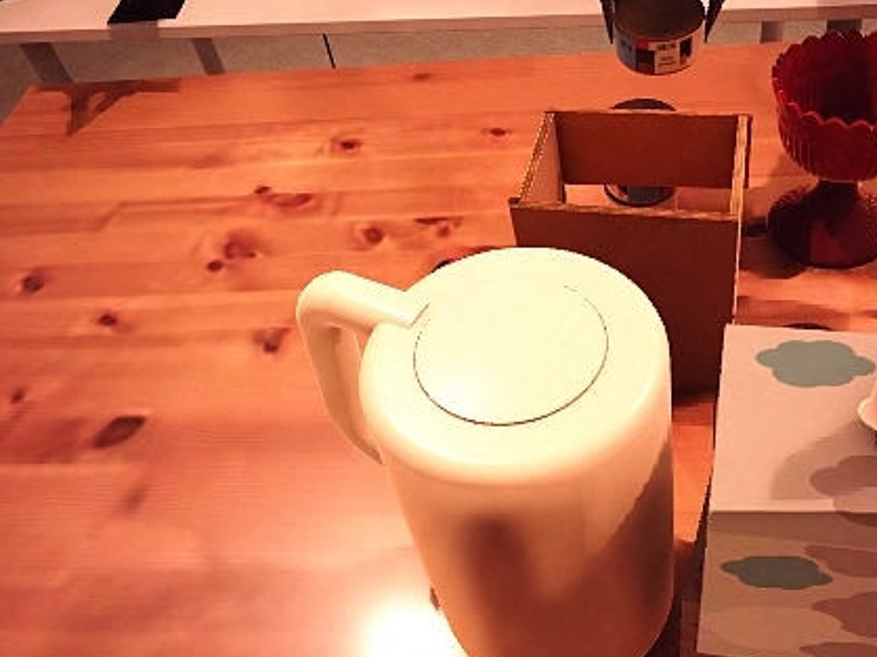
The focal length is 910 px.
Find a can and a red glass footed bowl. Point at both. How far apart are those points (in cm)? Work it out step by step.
Can: at (659, 28), depth: about 66.0 cm
Red glass footed bowl: at (869, 103), depth: about 76.0 cm
Difference across the image: about 19.0 cm
Depth difference = 76.0 - 66.0 = 10.0 cm
Total distance = sqrt(difference across the image^2 + depth difference^2) = sqrt(19.0^2 + 10.0^2) = 21.5 cm
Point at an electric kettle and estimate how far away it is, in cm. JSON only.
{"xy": [510, 469], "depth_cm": 37.5}
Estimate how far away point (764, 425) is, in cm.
38.9
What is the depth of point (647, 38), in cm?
65.3
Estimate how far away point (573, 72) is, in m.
1.01
